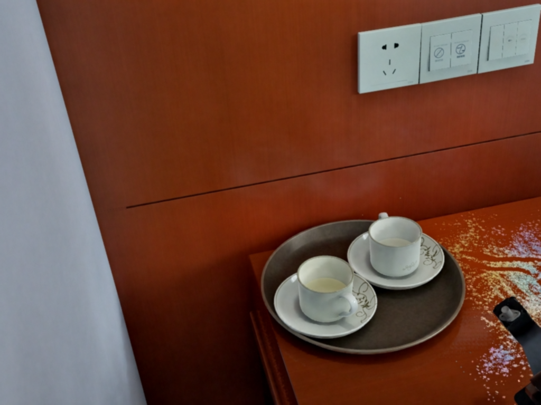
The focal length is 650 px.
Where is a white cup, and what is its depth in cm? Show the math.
Location: (393, 240)
Edges: (390, 276), (396, 216)
Size in the image = sqrt((396 - 390)^2 + (276 - 216)^2) = 60 px
True size ≈ 8.7 cm
Depth = focal length * true size / size in the image = 650 * 8.7 / 60 = 94.2 cm
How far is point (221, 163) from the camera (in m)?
0.916
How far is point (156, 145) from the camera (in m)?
0.879
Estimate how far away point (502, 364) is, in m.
0.781
